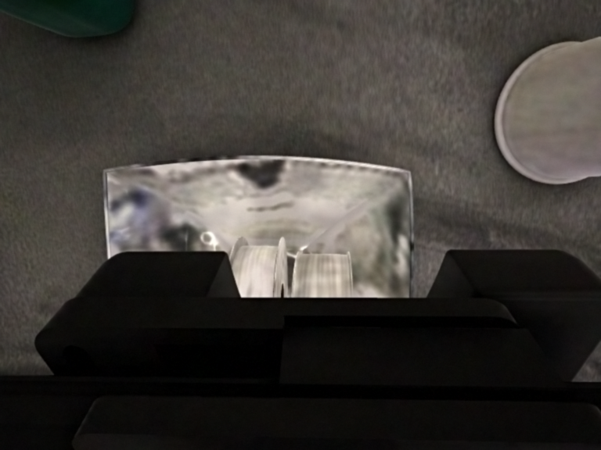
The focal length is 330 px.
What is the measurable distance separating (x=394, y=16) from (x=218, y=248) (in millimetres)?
198

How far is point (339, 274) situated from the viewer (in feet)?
0.539

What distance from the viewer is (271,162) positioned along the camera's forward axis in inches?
7.49

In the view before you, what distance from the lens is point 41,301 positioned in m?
0.268

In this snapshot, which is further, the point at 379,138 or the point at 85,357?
the point at 379,138

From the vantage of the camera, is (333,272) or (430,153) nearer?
(333,272)

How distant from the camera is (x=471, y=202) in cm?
23.5

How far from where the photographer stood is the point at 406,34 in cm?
21.6

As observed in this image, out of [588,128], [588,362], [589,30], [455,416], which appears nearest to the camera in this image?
[455,416]

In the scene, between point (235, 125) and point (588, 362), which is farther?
point (588, 362)

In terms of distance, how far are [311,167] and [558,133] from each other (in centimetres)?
13.4

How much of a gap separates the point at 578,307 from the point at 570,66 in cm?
18.8

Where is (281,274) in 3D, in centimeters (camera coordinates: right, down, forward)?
(-1.2, 3.1, 20.4)

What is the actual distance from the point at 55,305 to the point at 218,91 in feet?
0.708

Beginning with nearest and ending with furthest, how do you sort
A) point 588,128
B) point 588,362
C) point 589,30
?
point 588,128 → point 589,30 → point 588,362

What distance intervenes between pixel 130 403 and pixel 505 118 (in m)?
0.254

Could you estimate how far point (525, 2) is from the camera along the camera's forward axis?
21.0 cm

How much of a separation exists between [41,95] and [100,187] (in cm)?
7.5

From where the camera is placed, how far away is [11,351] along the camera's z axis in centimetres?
27.8

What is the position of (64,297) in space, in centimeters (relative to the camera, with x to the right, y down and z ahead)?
(-19.0, 5.8, 26.6)

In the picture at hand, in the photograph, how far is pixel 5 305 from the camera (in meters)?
0.270

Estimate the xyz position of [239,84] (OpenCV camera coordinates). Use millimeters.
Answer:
(-43, -97, 228)

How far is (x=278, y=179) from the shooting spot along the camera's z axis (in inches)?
7.98
